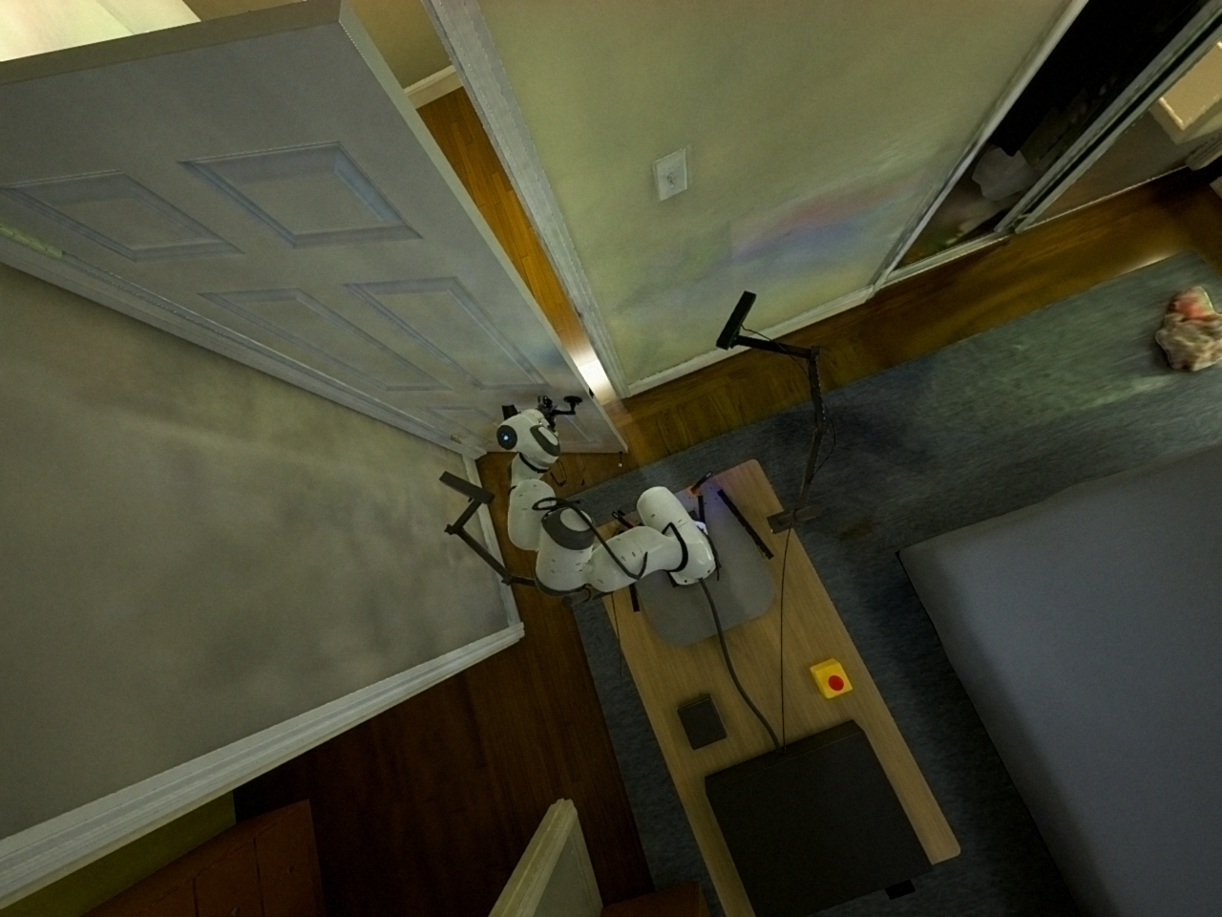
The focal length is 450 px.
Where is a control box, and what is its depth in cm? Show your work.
Position in the image: (804, 855)
Opposite edges: (732, 857), (896, 793)
Span in the image = sqrt((896 - 732)^2 + (857 - 793)^2) = 176 px
Actual span: about 47.8 cm
Distance from the camera = focal length * actual span / span in the image = 450 * 47.8 / 176 = 122.2 cm
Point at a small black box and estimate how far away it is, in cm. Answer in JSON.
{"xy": [705, 721], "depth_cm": 135.6}
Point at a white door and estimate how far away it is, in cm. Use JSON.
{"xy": [158, 147], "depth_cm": 58.9}
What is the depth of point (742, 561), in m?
1.473
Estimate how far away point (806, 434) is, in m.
2.252
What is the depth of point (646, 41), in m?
0.840
